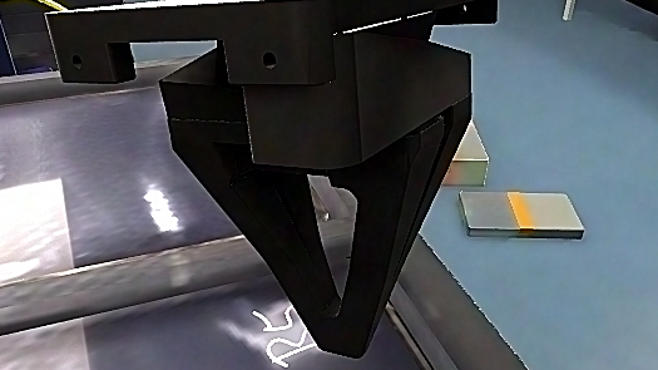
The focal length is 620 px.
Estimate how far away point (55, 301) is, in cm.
21.3
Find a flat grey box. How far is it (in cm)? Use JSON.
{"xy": [471, 223], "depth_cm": 213.6}
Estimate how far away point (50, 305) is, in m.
0.213
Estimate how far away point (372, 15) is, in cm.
10.7
